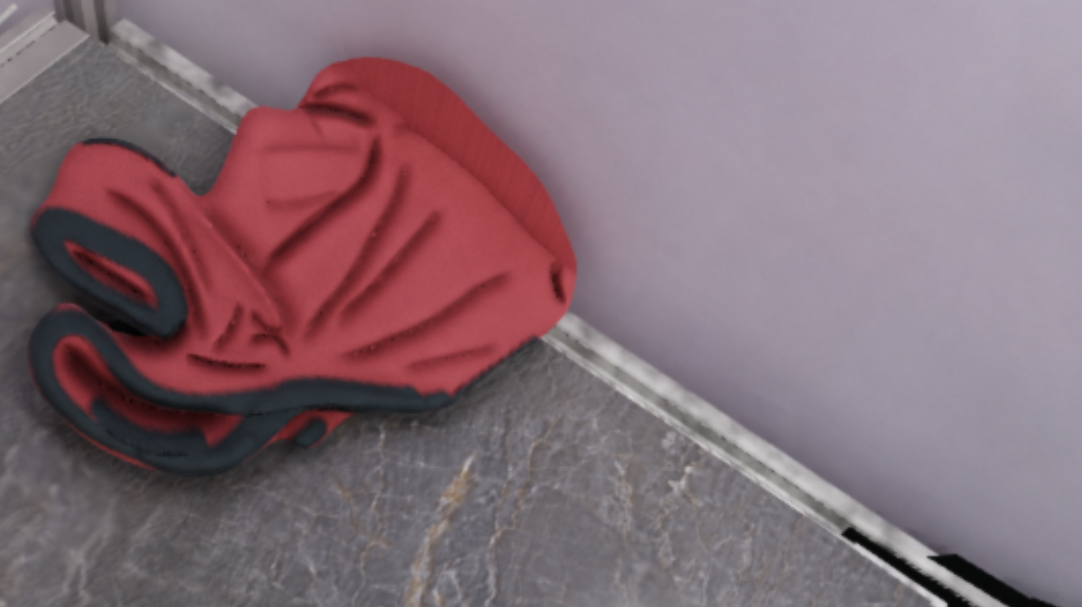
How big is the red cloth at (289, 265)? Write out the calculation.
Physical span ≈ 29.0 cm
Edge pixels: (26, 348), (543, 187)
Span in the image = √((543 - 26)² + (348 - 187)²) = 541 px
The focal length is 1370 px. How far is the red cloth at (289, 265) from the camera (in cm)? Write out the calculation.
Depth = focal length × physical span / span in the image = 1370 × 29.0 / 541 = 73.4 cm
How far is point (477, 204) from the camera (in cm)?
79.5
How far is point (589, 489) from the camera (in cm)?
74.4
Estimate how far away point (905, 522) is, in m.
0.821
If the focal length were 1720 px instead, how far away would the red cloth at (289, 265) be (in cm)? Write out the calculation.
Depth = focal length × physical span / span in the image = 1720 × 29.0 / 541 = 92.2 cm
